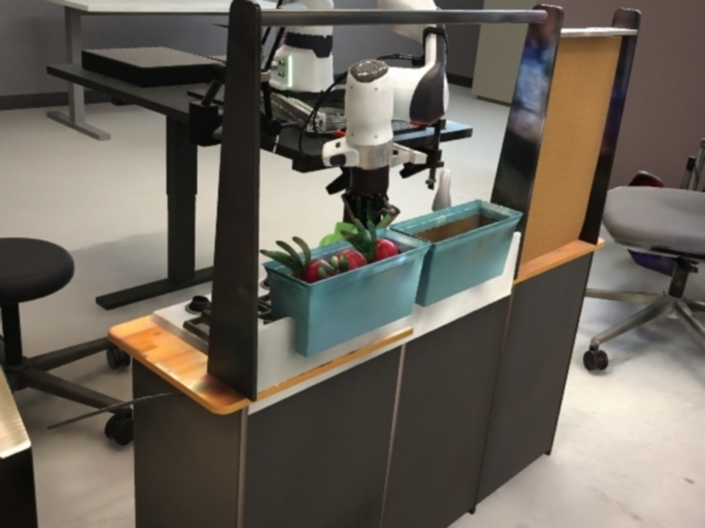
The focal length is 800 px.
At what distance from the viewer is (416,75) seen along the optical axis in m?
1.46

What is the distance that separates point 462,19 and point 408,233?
337 mm

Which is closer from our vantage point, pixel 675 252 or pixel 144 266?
pixel 675 252

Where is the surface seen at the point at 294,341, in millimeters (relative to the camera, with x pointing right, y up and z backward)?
(-81, -109, -1126)

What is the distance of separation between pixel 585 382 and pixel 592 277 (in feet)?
2.92

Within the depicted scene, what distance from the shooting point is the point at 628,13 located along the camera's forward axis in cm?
163.3

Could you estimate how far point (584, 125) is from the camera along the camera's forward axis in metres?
1.64

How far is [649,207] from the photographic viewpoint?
2.75 m

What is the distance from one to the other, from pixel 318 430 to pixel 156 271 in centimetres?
176.5

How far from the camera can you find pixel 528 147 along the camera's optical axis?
4.844 ft

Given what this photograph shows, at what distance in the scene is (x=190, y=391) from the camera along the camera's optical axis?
1.10 metres

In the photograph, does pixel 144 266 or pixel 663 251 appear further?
pixel 144 266

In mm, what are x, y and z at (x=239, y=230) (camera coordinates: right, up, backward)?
(-143, 43, -1015)

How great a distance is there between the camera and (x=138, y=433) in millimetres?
1310

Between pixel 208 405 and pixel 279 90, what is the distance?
1.18 meters

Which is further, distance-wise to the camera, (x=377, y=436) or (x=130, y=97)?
(x=130, y=97)

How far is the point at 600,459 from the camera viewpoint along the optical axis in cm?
202.4
